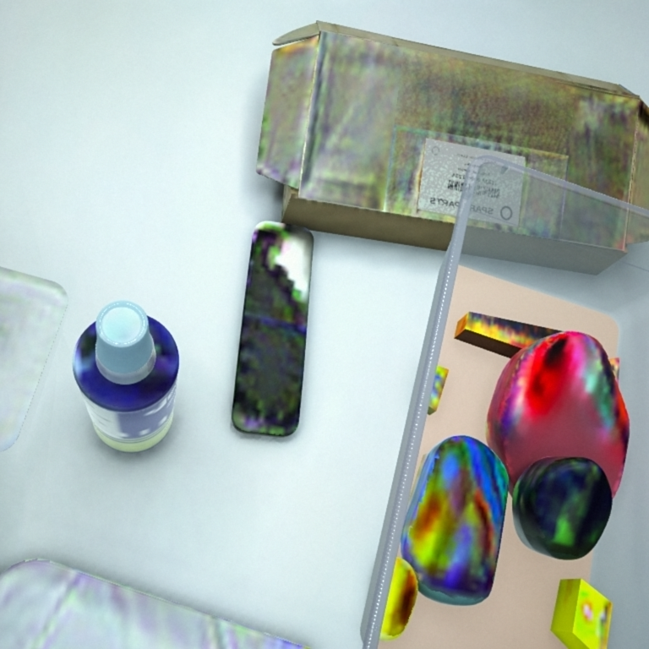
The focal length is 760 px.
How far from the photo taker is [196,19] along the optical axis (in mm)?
616

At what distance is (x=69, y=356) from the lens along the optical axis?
50.9cm

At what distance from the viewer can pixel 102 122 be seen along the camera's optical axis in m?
0.569

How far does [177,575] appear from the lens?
1.570ft

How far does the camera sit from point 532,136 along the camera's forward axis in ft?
1.833

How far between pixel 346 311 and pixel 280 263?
5.9 centimetres

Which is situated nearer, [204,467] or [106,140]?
[204,467]

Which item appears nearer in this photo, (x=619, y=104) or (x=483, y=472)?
(x=483, y=472)

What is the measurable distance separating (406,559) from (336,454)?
0.085 meters

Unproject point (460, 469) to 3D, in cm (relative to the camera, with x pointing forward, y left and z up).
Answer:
(48.3, -8.6, -9.2)

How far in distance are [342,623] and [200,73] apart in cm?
41.9

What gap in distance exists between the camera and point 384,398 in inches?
21.43

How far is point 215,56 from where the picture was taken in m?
0.608

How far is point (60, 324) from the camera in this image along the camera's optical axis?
51.4cm

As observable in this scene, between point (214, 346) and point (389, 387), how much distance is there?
12.8cm

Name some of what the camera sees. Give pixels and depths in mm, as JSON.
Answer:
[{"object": "dark rounded slab", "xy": [274, 335], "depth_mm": 534}, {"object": "yellow block", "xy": [576, 613], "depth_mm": 490}]

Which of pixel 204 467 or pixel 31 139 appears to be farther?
pixel 31 139

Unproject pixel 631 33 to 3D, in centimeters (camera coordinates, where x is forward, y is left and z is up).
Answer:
(70.9, -28.6, 27.1)
